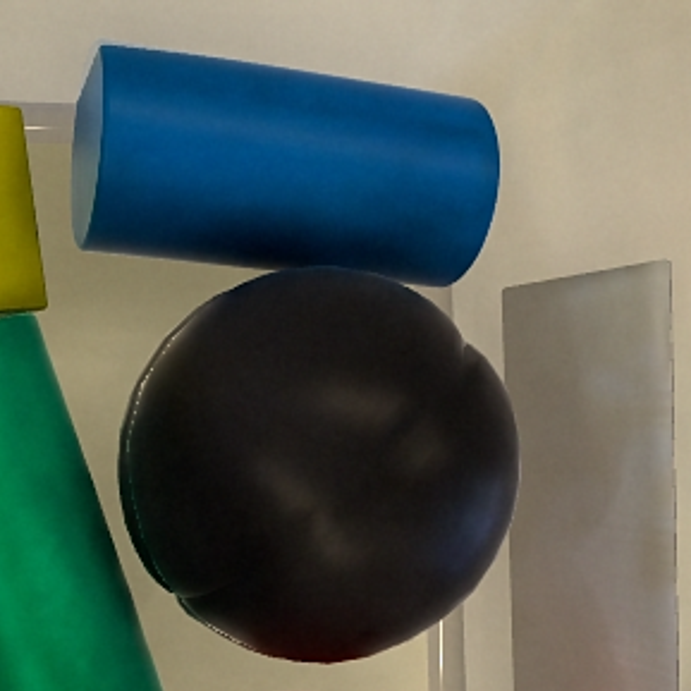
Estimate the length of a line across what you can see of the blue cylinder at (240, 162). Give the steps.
Real span ≈ 6.3 cm
Opposite edges: (71, 145), (497, 189)
Span in the image = √((497 − 71)² + (189 − 145)²) = 428 px
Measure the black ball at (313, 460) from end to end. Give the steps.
Real span ≈ 5.3 cm
Opposite edges: (177, 324), (459, 606)
Span in the image = √((459 − 177)² + (606 − 324)²) = 399 px
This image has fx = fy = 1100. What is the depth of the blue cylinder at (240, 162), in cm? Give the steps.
Depth = focal length × real span / span in the image = 1100 × 6.3 / 428 = 16.2 cm
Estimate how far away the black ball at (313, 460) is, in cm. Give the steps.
Depth = focal length × real span / span in the image = 1100 × 5.3 / 399 = 14.6 cm
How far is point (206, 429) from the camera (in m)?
0.136
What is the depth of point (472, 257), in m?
0.169
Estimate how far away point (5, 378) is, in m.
0.146
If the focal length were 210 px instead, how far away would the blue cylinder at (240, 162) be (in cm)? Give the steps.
Depth = focal length × real span / span in the image = 210 × 6.3 / 428 = 3.1 cm
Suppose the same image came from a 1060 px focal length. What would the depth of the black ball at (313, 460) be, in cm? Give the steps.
Depth = focal length × real span / span in the image = 1060 × 5.3 / 399 = 14.1 cm
